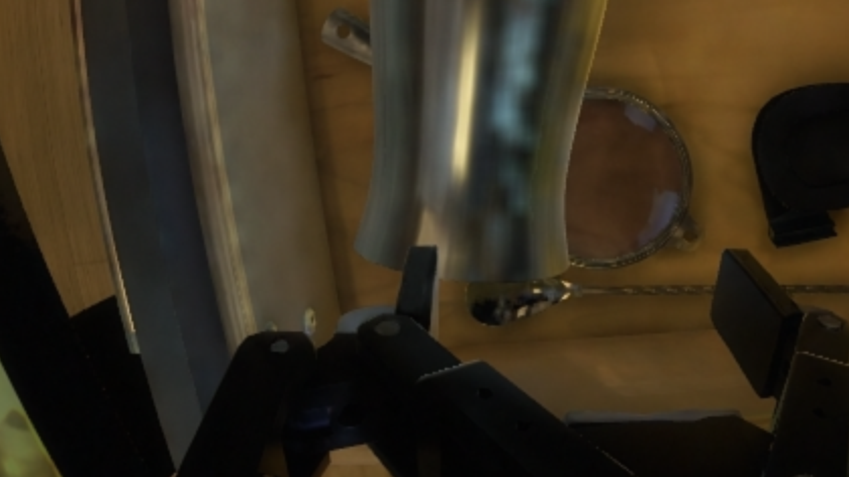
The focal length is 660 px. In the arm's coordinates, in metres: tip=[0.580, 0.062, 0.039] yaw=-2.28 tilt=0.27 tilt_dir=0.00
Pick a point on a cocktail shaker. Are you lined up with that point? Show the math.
Cocktail shaker: at (516, 25)
Going straight down, the gripper lands at: (572, 205)
Gap right in the picture ≈ -0.019 m
Gap up in the picture ≈ 0.063 m
Picture right, in the arm's axes = (cos(yaw), sin(yaw)) = (cos(-2.28), sin(-2.28)) = (-0.651, -0.759)
Picture up, in the arm's axes = (-sin(yaw), cos(yaw)) = (0.759, -0.651)
Move = gap right * picture right + gap up * picture up = -0.019 * (-0.651, -0.759) + 0.063 * (0.759, -0.651) = (0.060, -0.027) m
Goal = tip + move = (0.580, 0.062) + (0.060, -0.027) = (0.640, 0.035) m
Distance to move = sqrt(0.060^2 + (-0.027)^2) = 0.066 m
Lined up (within 0.02 m)? 0.066 >= 0.02, so no
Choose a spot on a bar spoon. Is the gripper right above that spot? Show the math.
Bar spoon: at (490, 296)
Going straight down, the gripper lands at: (572, 205)
Gap right in the picture ≈ -0.032 m
Gap up in the picture ≈ -0.044 m
Picture right, in the arm's axes = (cos(yaw), sin(yaw)) = (cos(-2.28), sin(-2.28)) = (-0.651, -0.759)
Picture up, in the arm's axes = (-sin(yaw), cos(yaw)) = (0.759, -0.651)
Move = gap right * picture right + gap up * picture up = -0.032 * (-0.651, -0.759) + (-0.044) * (0.759, -0.651) = (-0.013, 0.053) m
Goal = tip + move = (0.580, 0.062) + (-0.013, 0.053) = (0.567, 0.115) m
Distance to move = sqrt((-0.013)^2 + 0.053^2) = 0.055 m
Lined up (within 0.02 m)? 0.055 >= 0.02, so no
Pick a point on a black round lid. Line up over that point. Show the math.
Black round lid: at (811, 166)
Going straight down, the gripper lands at: (572, 205)
Gap right in the picture ≈ 0.101 m
Gap up in the picture ≈ 0.022 m
Picture right, in the arm's axes = (cos(yaw), sin(yaw)) = (cos(-2.28), sin(-2.28)) = (-0.651, -0.759)
Picture up, in the arm's axes = (-sin(yaw), cos(yaw)) = (0.759, -0.651)
Move = gap right * picture right + gap up * picture up = 0.101 * (-0.651, -0.759) + 0.022 * (0.759, -0.651) = (-0.049, -0.091) m
Goal = tip + move = (0.580, 0.062) + (-0.049, -0.091) = (0.531, -0.029) m
Distance to move = sqrt((-0.049)^2 + (-0.091)^2) = 0.103 m
Lined up to begin with (within 0.02 m)? 0.103 >= 0.02, so no
